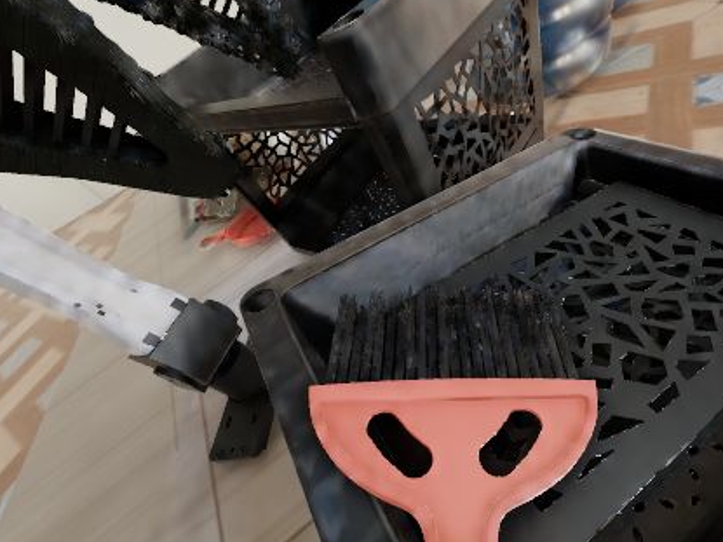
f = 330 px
- Distance (the black patterned panel at column 521, row 532, point column 208, row 107): 47.5 cm
- sensor-to-black patterned panel at column 521, row 532 distance: 11.1 cm
- d(the hand brush at column 471, row 406, point column 65, row 105): 15.9 cm
- direct distance point column 408, row 424–point column 479, row 497: 4.2 cm
- point column 479, row 497 z-depth: 10.9 cm
- the hand brush at column 471, row 406 z distance from camera: 14.1 cm
